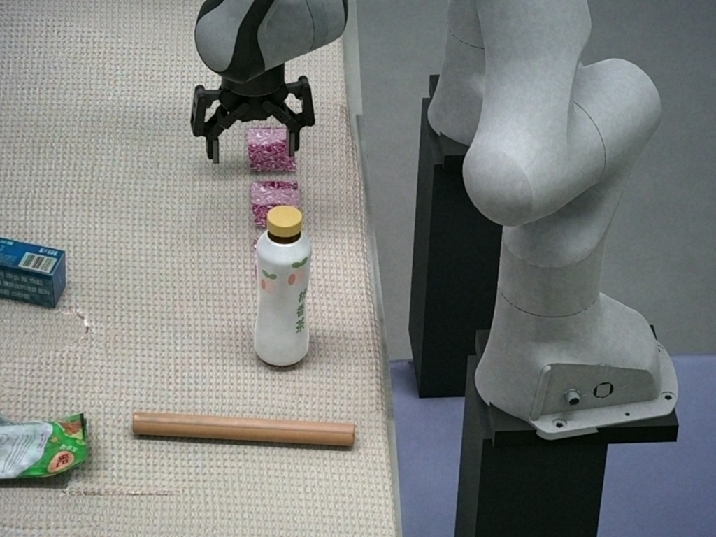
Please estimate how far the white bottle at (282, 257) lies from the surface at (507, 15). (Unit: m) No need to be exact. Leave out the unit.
0.4
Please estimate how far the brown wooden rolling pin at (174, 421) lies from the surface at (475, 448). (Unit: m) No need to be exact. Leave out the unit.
0.3
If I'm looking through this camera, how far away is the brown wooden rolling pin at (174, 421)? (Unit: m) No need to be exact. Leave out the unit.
3.2
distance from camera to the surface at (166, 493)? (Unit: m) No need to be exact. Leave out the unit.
3.1
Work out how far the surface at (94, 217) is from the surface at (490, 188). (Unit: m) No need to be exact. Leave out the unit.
0.7
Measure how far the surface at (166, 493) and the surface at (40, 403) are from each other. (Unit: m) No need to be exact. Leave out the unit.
0.2
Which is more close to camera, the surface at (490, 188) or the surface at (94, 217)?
surface at (490, 188)
